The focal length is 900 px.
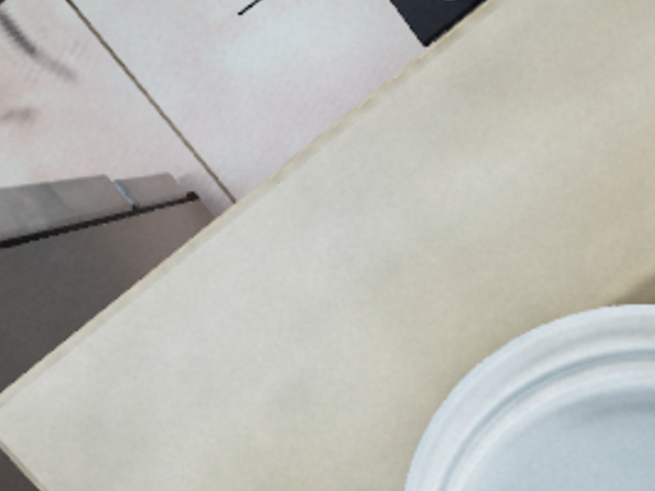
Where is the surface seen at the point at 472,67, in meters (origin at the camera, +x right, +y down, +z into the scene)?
(0.027, -0.033, 0.168)

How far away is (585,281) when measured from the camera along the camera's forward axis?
6.64 inches

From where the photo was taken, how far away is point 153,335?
186mm

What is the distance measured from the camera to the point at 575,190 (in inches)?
6.58

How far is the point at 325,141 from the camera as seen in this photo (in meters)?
0.175

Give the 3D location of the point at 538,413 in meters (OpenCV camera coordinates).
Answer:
(0.038, 0.030, 0.157)

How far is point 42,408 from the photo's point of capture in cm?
19.2

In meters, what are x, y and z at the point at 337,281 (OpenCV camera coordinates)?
(0.002, 0.007, 0.178)

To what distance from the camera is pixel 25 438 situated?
19.4 cm

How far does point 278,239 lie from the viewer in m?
0.179

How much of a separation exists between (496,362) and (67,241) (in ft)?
2.097

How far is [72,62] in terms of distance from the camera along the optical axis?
1127 mm

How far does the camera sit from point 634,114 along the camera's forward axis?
0.536ft

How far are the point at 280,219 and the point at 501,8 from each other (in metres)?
0.057

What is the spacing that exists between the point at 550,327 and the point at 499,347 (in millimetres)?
11
